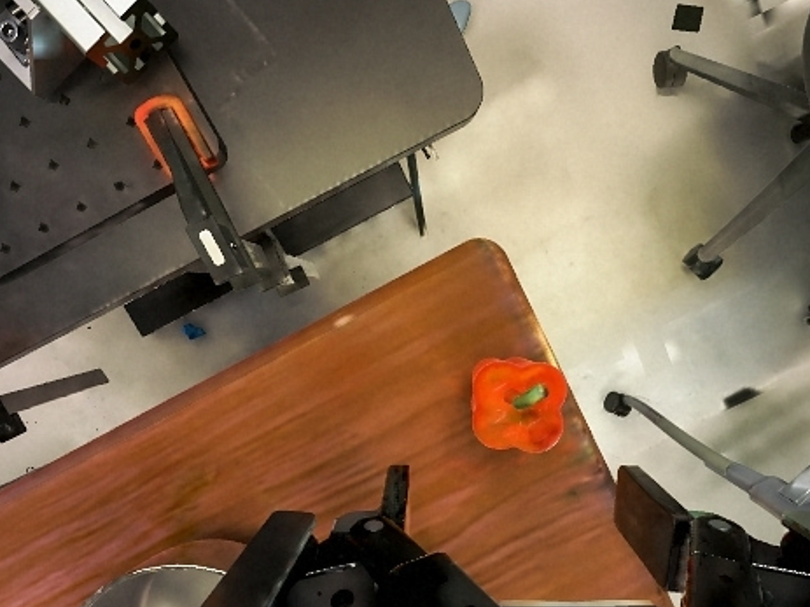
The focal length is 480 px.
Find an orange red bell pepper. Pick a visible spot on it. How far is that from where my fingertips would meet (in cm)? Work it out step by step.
Where the fingertips would meet: pixel (510, 483), depth: about 16.7 cm
Orange red bell pepper: pixel (502, 397), depth: about 21.9 cm
Ahead = object depth - fingertip depth = 21.9 - 16.7 = 5.2 cm
Right of the fingertips: about 0.5 cm
Down from the fingertips: about -2.6 cm
Distance = sqrt(ahead^2 + right^2 + down^2) = sqrt(5.2^2 + 0.5^2 + (-2.6)^2) = 5.8 cm
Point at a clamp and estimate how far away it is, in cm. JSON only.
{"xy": [160, 121], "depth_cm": 25.2}
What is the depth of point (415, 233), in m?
0.993
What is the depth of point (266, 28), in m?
0.275
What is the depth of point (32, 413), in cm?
99.9
